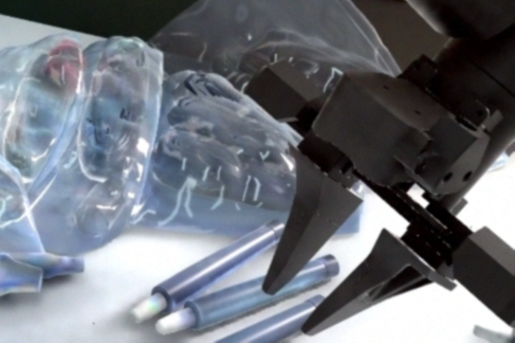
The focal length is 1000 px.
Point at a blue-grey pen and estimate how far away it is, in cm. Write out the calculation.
Pixel: (201, 319)
Opposite edges: (242, 282), (252, 309)
Apparent span = sqrt((252 - 242)^2 + (309 - 282)^2) = 29 px
Physical span ≈ 1.5 cm
Depth = focal length * physical span / apparent span = 1000 * 1.5 / 29 = 51.7 cm
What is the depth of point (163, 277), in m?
0.576
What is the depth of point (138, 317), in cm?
53.4
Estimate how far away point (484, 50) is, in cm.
47.7
